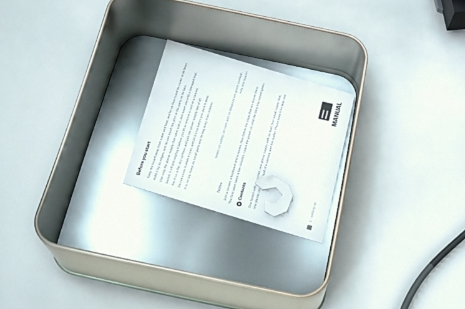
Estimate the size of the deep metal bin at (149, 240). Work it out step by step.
Actual span ≈ 18.6 cm
Edge pixels: (171, 297), (231, 9)
Span in pixels = sqrt((231 - 171)^2 + (297 - 9)^2) = 294 px
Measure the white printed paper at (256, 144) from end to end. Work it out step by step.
Actual span ≈ 13.6 cm
Edge pixels: (144, 111), (338, 169)
Span in pixels = sqrt((338 - 144)^2 + (169 - 111)^2) = 202 px
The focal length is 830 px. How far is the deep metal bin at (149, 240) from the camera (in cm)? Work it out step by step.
Distance from the camera = focal length * actual span / span in pixels = 830 * 18.6 / 294 = 52.5 cm
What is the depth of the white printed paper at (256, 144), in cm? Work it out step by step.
Distance from the camera = focal length * actual span / span in pixels = 830 * 13.6 / 202 = 55.9 cm
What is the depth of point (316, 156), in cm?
55.4
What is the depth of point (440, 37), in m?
0.607
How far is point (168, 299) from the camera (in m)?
0.514
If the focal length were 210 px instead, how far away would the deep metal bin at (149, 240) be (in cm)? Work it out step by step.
Distance from the camera = focal length * actual span / span in pixels = 210 * 18.6 / 294 = 13.3 cm
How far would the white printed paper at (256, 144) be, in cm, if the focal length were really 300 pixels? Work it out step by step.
Distance from the camera = focal length * actual span / span in pixels = 300 * 13.6 / 202 = 20.2 cm
